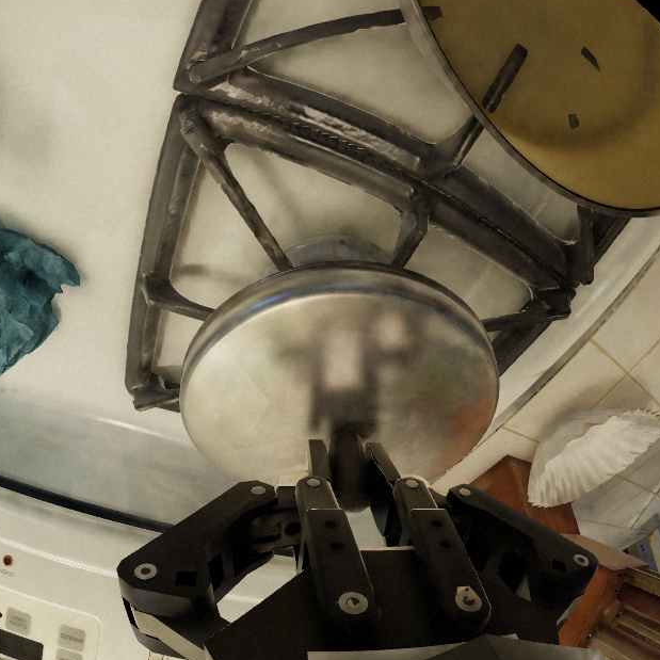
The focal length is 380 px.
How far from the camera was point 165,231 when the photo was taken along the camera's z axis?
0.19 meters

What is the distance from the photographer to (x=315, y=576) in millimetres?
71

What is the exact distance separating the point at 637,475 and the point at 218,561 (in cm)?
58.4

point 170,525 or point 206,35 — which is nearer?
point 206,35

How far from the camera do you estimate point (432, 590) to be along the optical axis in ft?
0.22

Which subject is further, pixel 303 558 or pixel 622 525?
pixel 622 525

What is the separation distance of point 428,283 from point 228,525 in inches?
4.18

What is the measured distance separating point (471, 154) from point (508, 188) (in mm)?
34

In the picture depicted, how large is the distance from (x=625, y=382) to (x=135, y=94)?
16.48 inches

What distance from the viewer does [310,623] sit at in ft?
0.19

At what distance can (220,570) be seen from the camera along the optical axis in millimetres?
87

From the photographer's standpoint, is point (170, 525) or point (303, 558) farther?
point (170, 525)

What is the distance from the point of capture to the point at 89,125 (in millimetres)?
155

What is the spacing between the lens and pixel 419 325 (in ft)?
0.44

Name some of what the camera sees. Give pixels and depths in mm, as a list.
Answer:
- burner grate (198, 60): 140 mm

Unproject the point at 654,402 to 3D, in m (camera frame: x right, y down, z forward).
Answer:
(0.351, 0.049, 0.303)

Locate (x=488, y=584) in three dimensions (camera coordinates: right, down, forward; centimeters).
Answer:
(4.3, 6.0, 7.5)

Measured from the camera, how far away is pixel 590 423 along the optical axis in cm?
23.7
